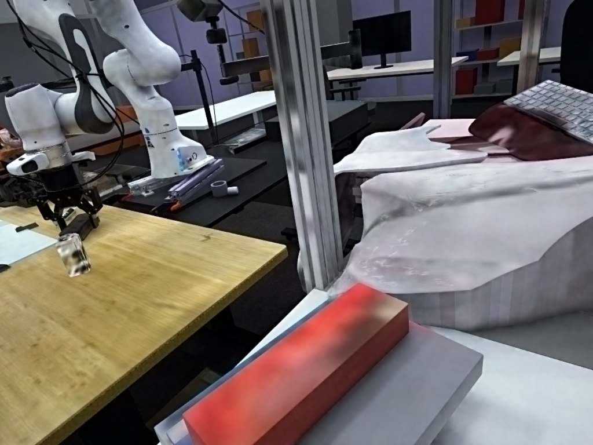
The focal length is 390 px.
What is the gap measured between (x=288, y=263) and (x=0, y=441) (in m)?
1.74

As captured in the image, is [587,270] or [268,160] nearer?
[587,270]

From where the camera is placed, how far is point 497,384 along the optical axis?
47.3cm

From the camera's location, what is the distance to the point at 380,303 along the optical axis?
0.42 metres

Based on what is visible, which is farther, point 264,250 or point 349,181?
point 349,181

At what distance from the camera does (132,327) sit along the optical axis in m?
0.60

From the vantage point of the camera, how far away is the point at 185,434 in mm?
404

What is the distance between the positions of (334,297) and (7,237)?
0.94 metres

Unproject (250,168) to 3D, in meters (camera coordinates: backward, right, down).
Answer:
(-1.399, -0.167, -0.195)

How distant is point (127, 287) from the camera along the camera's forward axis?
71.4cm

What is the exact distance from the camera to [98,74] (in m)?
0.90

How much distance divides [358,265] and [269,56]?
0.35 m

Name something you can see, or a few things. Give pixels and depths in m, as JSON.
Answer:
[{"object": "small blotchy block", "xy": [76, 252], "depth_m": 0.765}, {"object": "white keyboard", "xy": [542, 101], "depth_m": 0.811}]

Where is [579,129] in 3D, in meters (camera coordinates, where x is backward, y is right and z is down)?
(-0.691, 0.508, -0.167)

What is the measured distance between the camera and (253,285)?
2011 mm

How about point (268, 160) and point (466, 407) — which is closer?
point (466, 407)

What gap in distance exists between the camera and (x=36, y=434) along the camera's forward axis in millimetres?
445

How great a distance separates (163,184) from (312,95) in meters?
0.92
